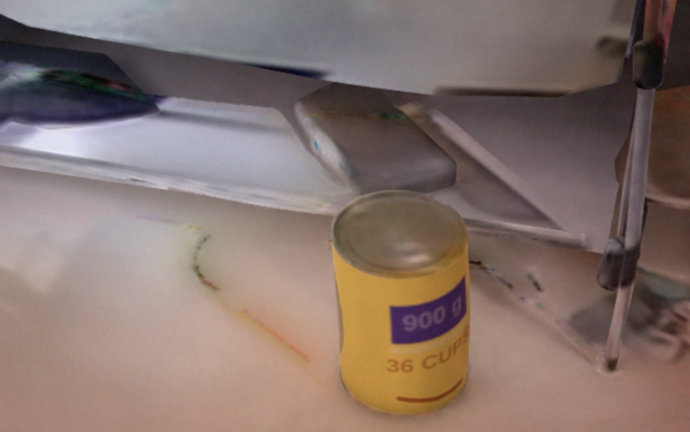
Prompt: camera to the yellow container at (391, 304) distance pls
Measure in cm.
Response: 109.0 cm.

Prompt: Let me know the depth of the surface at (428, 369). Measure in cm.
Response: 112.5 cm.

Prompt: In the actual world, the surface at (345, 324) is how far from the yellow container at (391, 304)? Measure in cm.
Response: 5.5 cm.

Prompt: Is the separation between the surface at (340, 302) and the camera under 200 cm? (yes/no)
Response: Yes.

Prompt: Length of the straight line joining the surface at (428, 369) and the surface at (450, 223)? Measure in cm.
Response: 10.6 cm.

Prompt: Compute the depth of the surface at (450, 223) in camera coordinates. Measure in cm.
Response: 112.7 cm.

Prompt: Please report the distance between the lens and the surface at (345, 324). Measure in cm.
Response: 113.1 cm.

